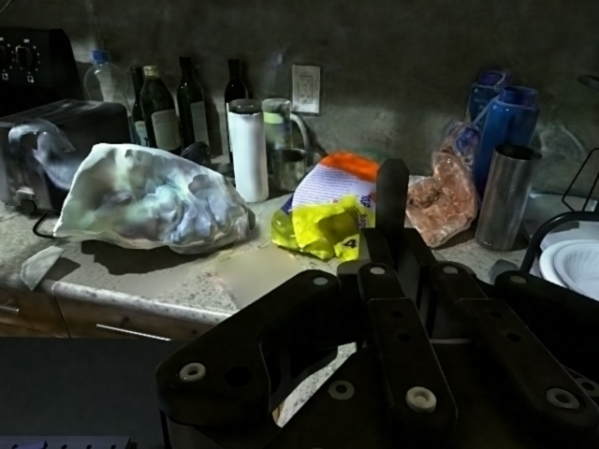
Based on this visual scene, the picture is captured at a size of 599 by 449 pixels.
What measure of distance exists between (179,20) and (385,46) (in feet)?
1.714

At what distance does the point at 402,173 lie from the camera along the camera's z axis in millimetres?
157

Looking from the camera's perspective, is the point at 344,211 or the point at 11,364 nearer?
the point at 11,364

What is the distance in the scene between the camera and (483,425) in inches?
2.89

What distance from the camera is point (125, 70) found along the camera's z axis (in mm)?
1148

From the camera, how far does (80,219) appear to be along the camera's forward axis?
612mm

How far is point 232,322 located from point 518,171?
696 mm

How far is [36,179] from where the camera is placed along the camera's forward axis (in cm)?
84.7

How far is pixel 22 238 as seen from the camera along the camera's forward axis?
80.6cm

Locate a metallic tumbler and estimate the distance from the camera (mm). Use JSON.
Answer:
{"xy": [503, 205], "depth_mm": 704}

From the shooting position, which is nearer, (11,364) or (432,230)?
(11,364)

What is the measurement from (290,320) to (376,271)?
0.034 metres

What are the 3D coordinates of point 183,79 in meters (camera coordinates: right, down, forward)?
(-0.291, -0.366, 1.044)

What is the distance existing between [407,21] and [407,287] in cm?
90.7

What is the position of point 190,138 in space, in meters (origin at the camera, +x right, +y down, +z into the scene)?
(-0.291, -0.229, 1.104)

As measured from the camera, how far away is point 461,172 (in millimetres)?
808

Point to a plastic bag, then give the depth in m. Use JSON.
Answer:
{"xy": [449, 204], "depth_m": 0.794}

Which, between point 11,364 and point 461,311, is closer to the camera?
point 461,311

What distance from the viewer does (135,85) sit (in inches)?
42.84

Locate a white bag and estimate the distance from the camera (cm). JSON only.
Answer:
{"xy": [185, 205], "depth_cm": 71.0}
